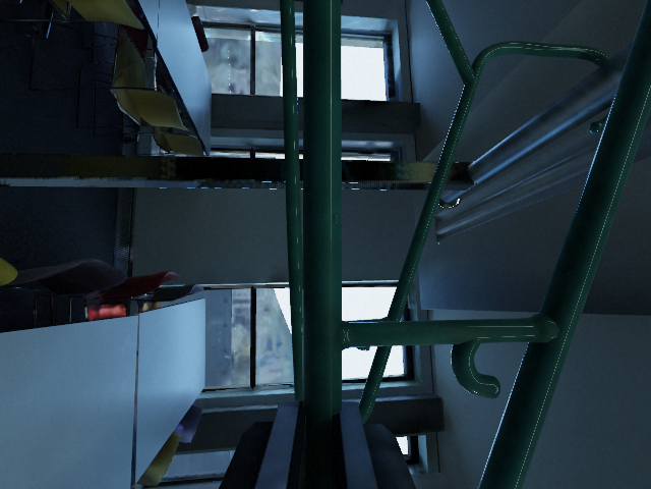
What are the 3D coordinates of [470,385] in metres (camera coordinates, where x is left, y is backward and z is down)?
(-0.033, -0.082, 0.032)

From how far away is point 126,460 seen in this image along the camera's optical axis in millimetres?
1516

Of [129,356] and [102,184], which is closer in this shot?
[102,184]

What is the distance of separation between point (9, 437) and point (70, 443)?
0.968ft

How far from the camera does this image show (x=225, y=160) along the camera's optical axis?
1.166ft

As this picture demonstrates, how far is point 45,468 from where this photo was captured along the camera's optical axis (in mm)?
991

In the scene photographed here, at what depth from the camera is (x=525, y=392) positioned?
83 millimetres

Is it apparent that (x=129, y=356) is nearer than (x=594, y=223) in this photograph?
No

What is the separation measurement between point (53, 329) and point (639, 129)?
1.300 metres

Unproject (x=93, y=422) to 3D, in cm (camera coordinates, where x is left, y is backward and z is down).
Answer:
(80.1, -124.6, 61.1)

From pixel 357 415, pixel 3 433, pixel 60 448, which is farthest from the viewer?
pixel 60 448

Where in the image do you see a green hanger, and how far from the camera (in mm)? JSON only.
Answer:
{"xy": [317, 241], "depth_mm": 77}

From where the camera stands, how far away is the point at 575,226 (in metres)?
0.088

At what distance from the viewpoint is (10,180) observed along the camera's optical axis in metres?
0.334

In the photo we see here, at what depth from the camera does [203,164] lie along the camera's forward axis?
352 mm

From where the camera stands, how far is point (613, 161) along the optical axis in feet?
0.285

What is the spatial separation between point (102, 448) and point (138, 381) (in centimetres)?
36.4

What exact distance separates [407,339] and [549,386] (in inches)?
1.37
